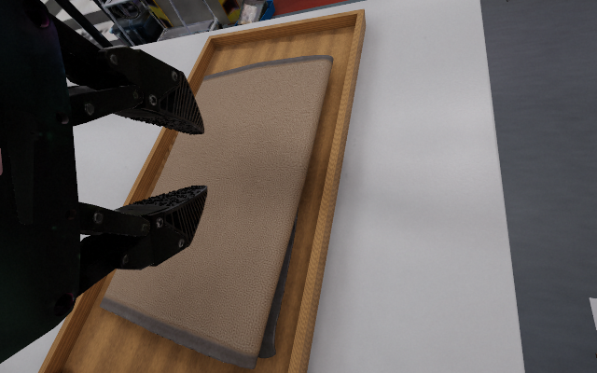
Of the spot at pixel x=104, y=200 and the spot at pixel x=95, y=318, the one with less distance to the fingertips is the spot at pixel x=95, y=318.
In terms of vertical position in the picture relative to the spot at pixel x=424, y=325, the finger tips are further up.
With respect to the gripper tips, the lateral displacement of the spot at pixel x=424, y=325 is 6.7 inches to the right.
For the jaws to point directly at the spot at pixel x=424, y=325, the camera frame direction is down.
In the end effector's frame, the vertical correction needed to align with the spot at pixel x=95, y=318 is 6.8 inches down.
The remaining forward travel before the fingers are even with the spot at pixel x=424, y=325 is 0.4 inches.
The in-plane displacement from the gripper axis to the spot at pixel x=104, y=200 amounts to 8.8 inches to the left and 2.3 inches down.
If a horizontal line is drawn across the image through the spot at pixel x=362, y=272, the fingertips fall above it.
